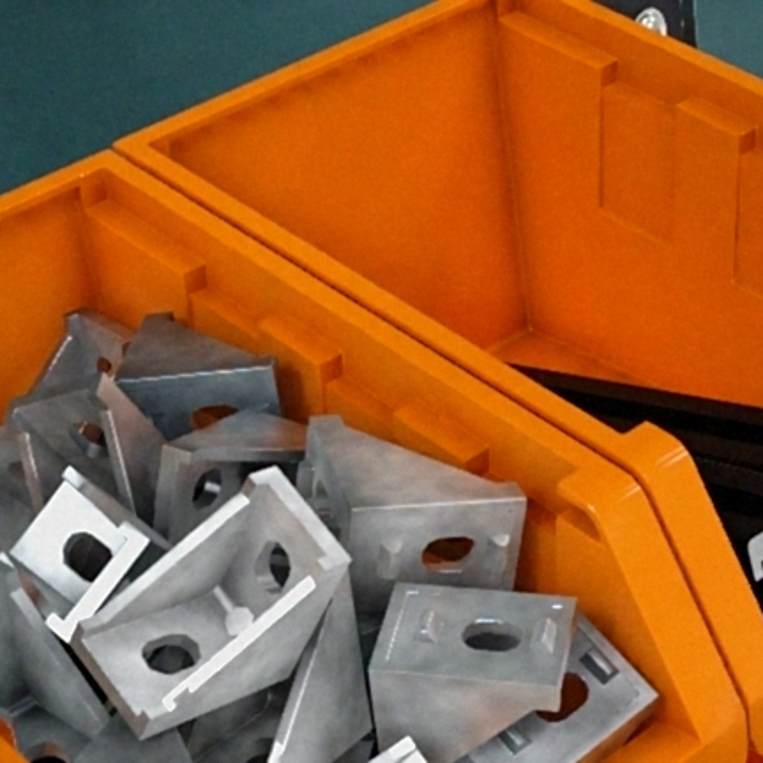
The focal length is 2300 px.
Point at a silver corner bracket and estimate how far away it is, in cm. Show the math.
Position in the image: (424, 675)
Endpoints: (369, 668), (561, 685)
Span in pixels = √((561 − 369)² + (685 − 668)²) = 193 px
Physical span ≈ 2.9 cm
Depth = focal length × physical span / span in pixels = 2300 × 2.9 / 193 = 34.6 cm
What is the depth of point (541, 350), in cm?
52.1
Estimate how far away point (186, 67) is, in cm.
66.4
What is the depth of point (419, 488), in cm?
35.7
